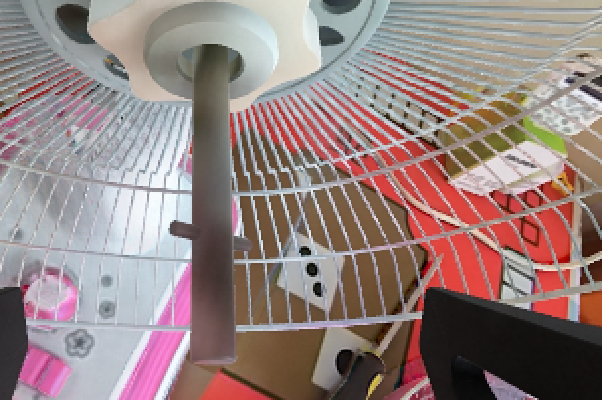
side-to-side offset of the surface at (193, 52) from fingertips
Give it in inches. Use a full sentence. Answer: In the left-right direction, the surface at (193, 52) is displaced from the claw by 0.3 inches to the left.
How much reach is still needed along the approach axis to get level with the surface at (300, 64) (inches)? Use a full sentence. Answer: The remaining forward travel before the fingers are even with the surface at (300, 64) is 1.7 inches.
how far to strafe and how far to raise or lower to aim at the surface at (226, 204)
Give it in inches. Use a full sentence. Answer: Centering the claw on the surface at (226, 204) means moving it 0.0 inches to the right and 0.8 inches up.
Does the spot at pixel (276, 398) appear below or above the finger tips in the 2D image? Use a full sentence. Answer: The spot at pixel (276, 398) appears below the finger tips in the 2D image.
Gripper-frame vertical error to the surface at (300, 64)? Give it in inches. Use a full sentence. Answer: The up/down offset of the surface at (300, 64) from the tool axis, in the gripper's frame, is 1.8 inches up.
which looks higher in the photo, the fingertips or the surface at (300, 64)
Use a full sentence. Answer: In the photo, the surface at (300, 64) appears higher than the fingertips.
